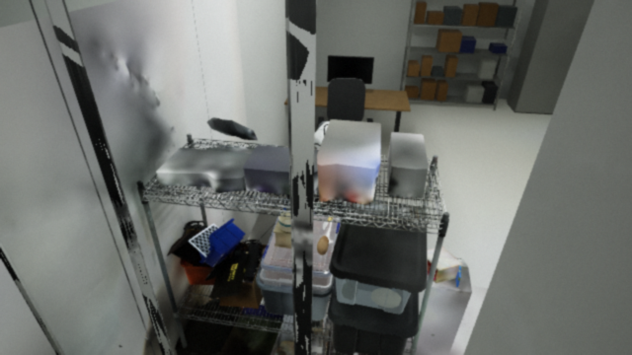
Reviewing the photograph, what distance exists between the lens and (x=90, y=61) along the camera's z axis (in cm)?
141.2

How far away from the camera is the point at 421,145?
1.780 metres

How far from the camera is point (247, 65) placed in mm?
3228

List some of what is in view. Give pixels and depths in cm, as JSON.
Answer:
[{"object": "large box", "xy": [356, 164], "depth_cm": 154.6}, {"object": "blue bin", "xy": [225, 243], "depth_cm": 212.3}]

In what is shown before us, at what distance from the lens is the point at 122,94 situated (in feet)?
5.306

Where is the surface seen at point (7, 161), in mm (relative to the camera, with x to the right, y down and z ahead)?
(-906, -48, 1117)

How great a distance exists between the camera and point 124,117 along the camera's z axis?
1645mm

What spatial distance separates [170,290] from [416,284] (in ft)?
4.267

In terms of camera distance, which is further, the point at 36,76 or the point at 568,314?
the point at 36,76

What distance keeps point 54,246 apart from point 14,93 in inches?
20.80

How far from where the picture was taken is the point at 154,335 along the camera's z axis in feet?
6.787

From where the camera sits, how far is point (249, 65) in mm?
3281

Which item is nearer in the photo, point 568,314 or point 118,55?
point 568,314

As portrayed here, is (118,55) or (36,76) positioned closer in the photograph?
(36,76)

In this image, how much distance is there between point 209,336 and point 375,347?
1.081 meters

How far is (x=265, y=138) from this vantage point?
13.218 ft

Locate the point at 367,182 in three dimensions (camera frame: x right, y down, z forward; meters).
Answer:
(0.213, 0.022, 1.563)

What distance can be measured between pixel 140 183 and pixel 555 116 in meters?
1.577
